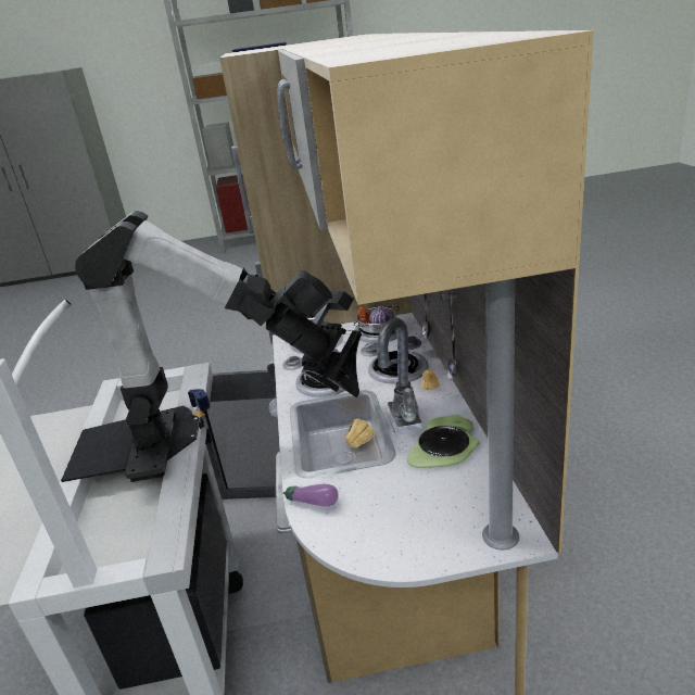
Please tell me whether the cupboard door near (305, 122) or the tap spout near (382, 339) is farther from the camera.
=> The tap spout.
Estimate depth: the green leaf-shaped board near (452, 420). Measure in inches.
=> 45.7 inches.
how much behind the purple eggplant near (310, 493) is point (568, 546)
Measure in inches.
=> 22.3 inches.
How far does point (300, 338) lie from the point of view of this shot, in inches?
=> 42.1 inches.
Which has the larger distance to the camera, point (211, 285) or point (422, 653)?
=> Point (422, 653).
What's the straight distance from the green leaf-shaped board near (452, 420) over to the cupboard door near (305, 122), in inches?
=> 24.2 inches.
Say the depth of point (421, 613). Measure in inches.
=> 49.4 inches.
